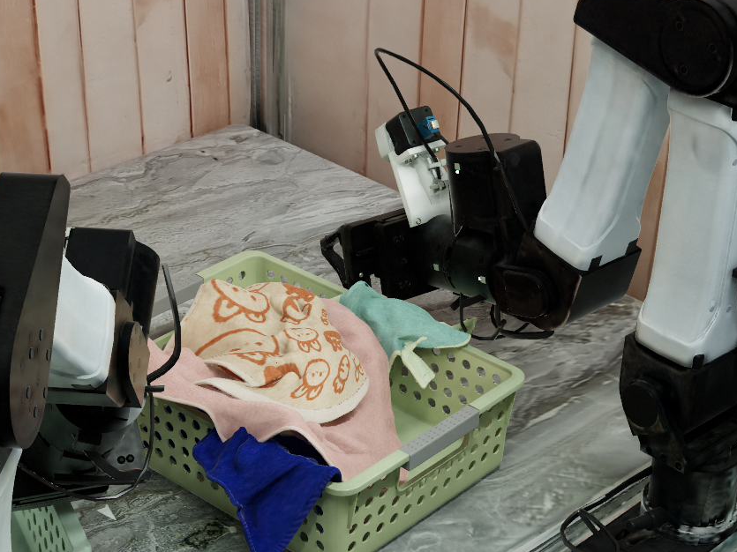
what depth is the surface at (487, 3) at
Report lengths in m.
1.65 metres.
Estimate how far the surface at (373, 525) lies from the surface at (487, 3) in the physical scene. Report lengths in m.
0.65 metres.
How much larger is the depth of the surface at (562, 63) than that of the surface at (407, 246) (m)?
0.26 metres.
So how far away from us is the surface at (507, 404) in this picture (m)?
1.26 metres.
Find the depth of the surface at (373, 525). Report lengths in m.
1.18 metres.
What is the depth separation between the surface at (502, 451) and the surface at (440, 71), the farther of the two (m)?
0.44 metres.
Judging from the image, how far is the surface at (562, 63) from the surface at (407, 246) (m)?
0.35 metres.
